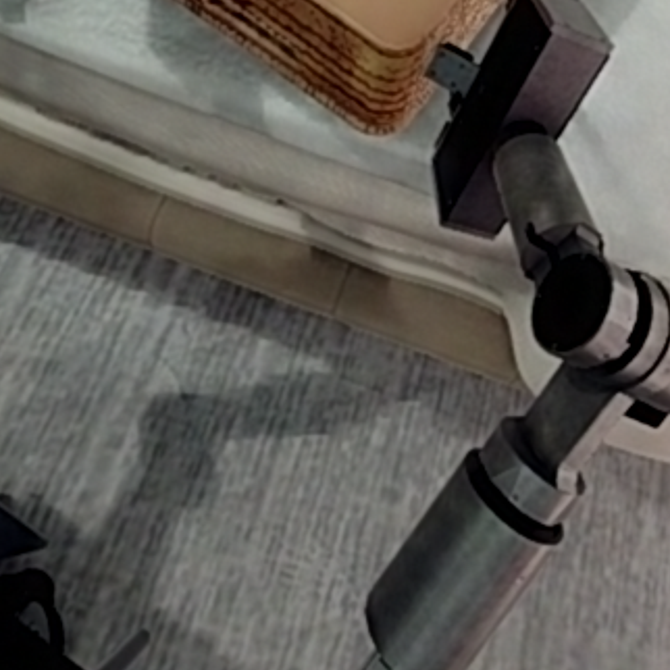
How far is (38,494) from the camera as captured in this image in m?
0.980

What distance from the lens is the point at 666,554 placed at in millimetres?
956

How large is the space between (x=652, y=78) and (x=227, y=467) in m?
0.730

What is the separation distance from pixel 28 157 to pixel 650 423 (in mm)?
712

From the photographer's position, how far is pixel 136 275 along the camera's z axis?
3.319 feet

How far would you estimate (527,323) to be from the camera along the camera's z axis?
2.380 feet

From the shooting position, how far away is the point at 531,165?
32.7 cm

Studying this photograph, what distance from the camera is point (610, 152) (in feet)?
1.867

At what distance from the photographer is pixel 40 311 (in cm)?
100.7

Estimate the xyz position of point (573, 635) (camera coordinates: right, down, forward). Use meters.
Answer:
(0.328, 0.373, 0.948)

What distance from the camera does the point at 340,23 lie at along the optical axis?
434mm

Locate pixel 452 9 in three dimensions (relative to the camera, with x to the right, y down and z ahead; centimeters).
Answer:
(8.7, -24.5, 43.4)

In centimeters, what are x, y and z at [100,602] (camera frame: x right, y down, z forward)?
(-25.6, 28.5, 96.5)

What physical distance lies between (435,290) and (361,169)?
19.6cm

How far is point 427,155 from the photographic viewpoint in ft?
1.929
